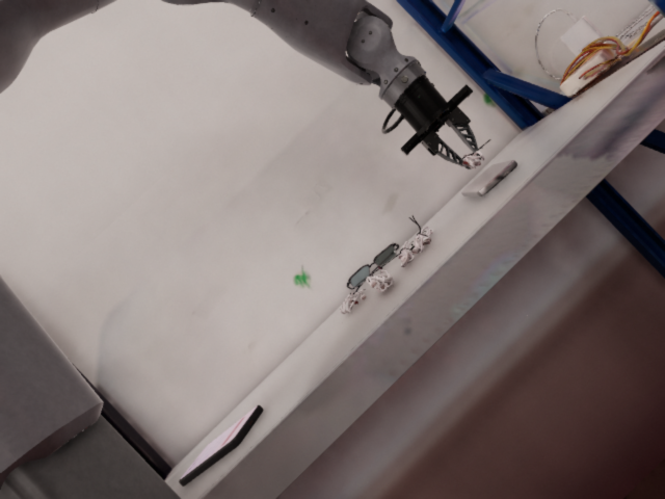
[request] Is it the white power strip at (586, 73) or the point at (23, 190) that's closer to the camera?
[reply] the white power strip at (586, 73)
[request] How long would a straight line from the point at (41, 397) to the white power strip at (586, 73) be? (Unit: inches)
[reply] 31 in
[request] Is the camera closer to the white cable at (382, 289) than to the glasses at (357, 281)?
[reply] yes
[request] The phone at (504, 169) — depth? (Unit: inches)
[reply] 21 in
